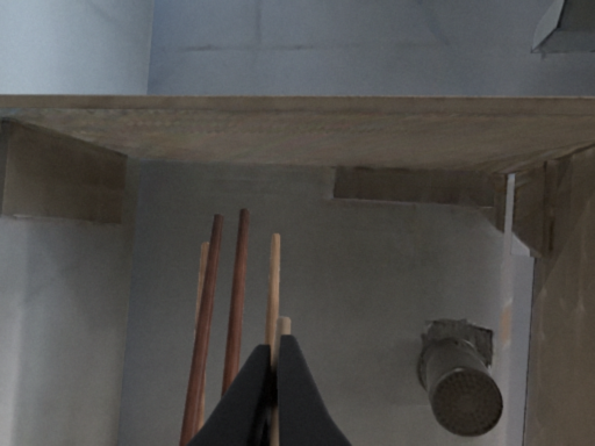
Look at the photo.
Give the depth of the red brown chopstick located at <231, 372> relative to the camera. (Unit: centimetres)
Answer: Estimated at 16.9 cm.
Estimate the camera's range to the surface at <214, 275>. (Unit: centimetres)
Answer: It's about 18.1 cm away.
the depth at the surface at <219, 445>? (Unit: centimetres)
Answer: About 6.1 cm.
If I'm looking through this camera, how far away is the surface at <196, 338>? (Unit: centimetres)
Answer: It's roughly 17.0 cm from the lens.
Range to the surface at <217, 436>? (Unit: centimetres)
Answer: Close to 6.3 cm.
Give an estimate of the distance between the surface at <219, 445> and the red brown chopstick located at <231, 372>. (Unit: centimetres)
Answer: ~11.2 cm
The surface at <259, 380> — depth? (Unit: centimetres)
Answer: It's 8.0 cm away.
Range to the surface at <212, 251>? (Unit: centimetres)
Answer: Close to 18.5 cm.
